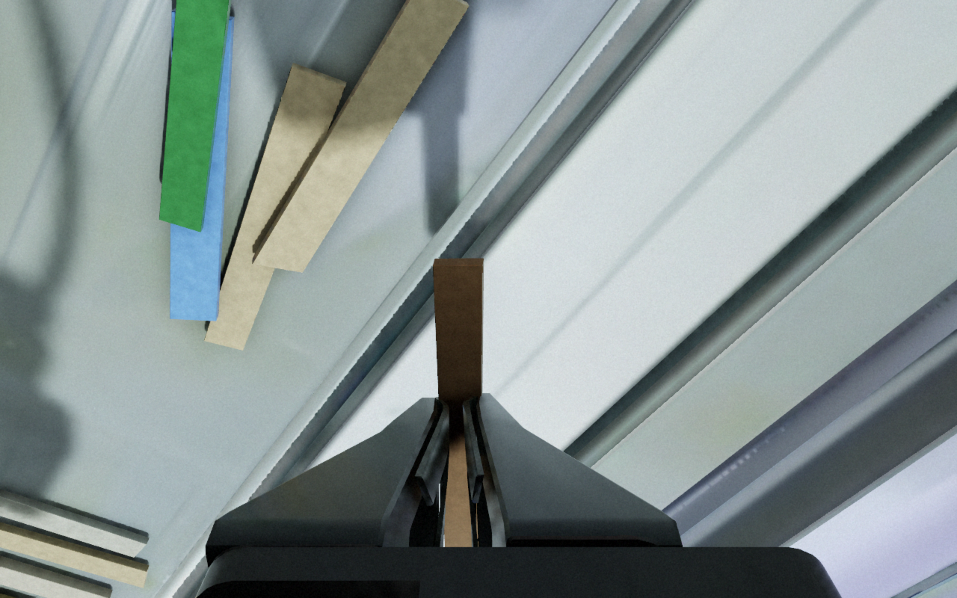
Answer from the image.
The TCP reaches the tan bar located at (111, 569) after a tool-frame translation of 5.4 inches to the left, 4.6 inches down and 3.1 inches forward.
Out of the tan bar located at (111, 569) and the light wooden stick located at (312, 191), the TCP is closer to the light wooden stick.
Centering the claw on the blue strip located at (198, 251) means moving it 2.8 inches to the left and 1.0 inches up.
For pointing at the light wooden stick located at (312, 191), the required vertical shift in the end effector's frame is up.
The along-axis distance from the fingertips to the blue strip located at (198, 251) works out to 1.9 inches.
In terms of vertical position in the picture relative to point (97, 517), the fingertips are further up.
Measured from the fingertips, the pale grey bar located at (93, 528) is 7.1 inches away.
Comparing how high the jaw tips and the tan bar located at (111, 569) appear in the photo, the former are higher.
